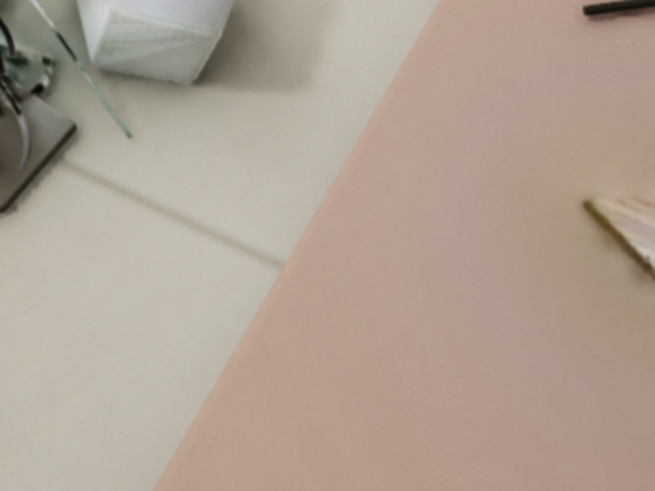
Input: Give an estimate of the distance between the spot at (496, 89) and the spot at (469, 28). Answer in inches. Reply in plain English.
Output: Best guess: 1.6 inches.
Input: At what distance from the camera does the spot at (569, 218) appear? Answer in inches. Reply in plain English.
Output: Maybe 35.2 inches.
Input: In this photo, does the black cable @ (609, 7) lie less than 50 inches from the point the shot was taken from? Yes or no?
Output: Yes.
